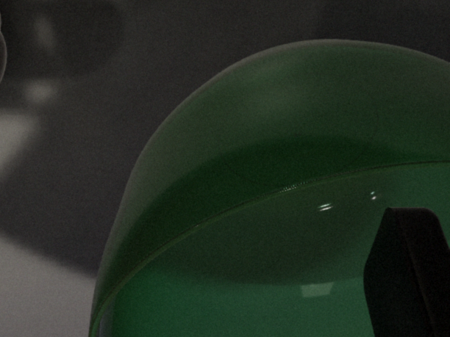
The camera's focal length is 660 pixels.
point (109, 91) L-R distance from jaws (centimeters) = left: 1.3
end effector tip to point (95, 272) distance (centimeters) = 19.3
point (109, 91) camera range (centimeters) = 22.7
